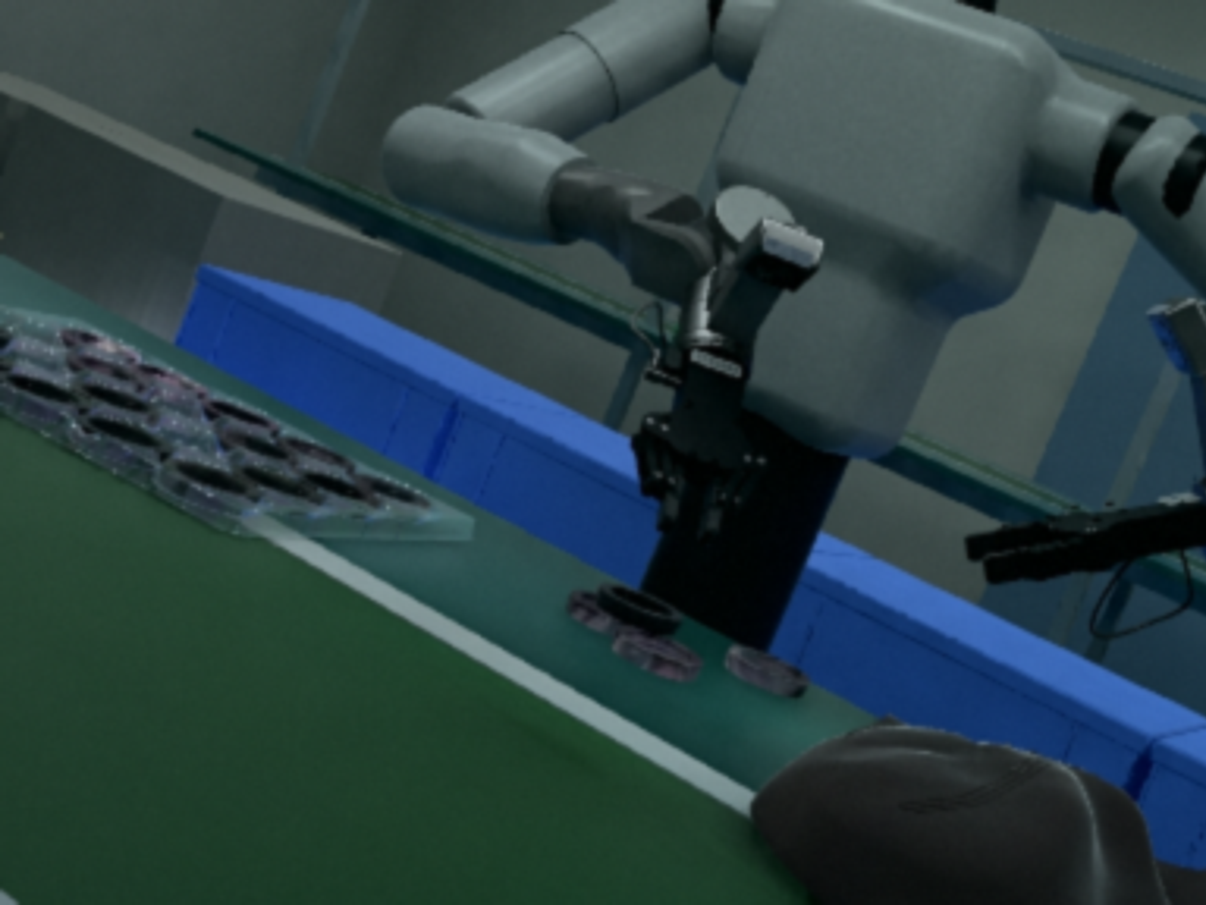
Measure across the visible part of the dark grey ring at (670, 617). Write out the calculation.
Actual span ≈ 5.6 cm
Edges: (596, 588), (678, 629)
Span in pixels = √((678 − 596)² + (629 − 588)²) = 92 px
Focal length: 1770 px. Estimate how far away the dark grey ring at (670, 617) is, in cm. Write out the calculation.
Distance from the camera = focal length × actual span ÷ span in pixels = 1770 × 5.6 ÷ 92 = 107.7 cm
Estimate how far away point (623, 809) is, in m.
0.775
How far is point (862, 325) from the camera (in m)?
1.462
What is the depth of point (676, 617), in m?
1.100
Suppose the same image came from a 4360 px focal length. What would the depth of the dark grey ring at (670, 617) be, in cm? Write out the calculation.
Distance from the camera = focal length × actual span ÷ span in pixels = 4360 × 5.6 ÷ 92 = 265.4 cm
